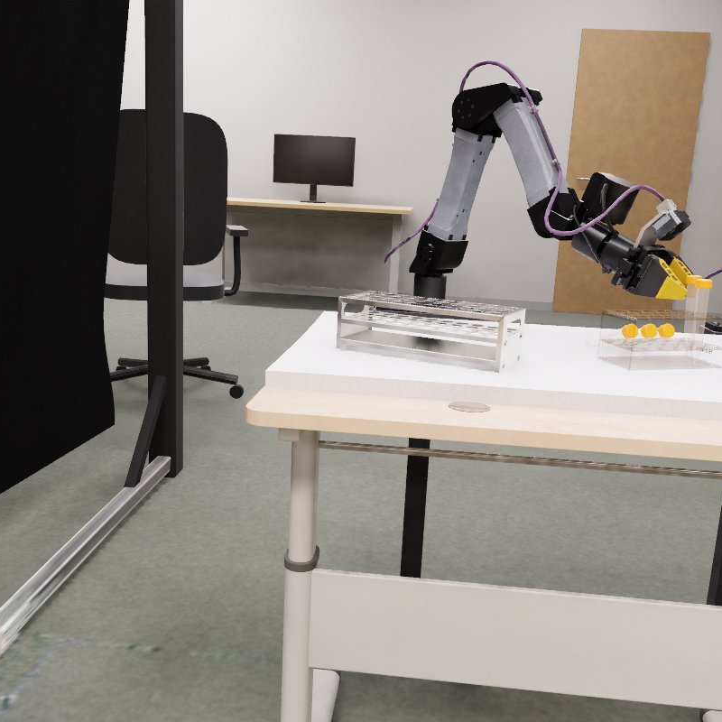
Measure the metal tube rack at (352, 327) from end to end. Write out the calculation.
True span ≈ 25.8 cm
Edges: (337, 321), (522, 341)
Span in pixels = √((522 - 337)² + (341 - 321)²) = 186 px
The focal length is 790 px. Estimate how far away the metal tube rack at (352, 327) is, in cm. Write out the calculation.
Depth = focal length × true span / span in pixels = 790 × 25.8 / 186 = 109.6 cm
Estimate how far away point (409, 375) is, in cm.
97.3
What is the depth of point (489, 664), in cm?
105.0
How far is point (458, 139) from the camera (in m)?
1.390
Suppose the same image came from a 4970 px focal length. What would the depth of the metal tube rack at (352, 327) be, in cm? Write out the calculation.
Depth = focal length × true span / span in pixels = 4970 × 25.8 / 186 = 689.4 cm
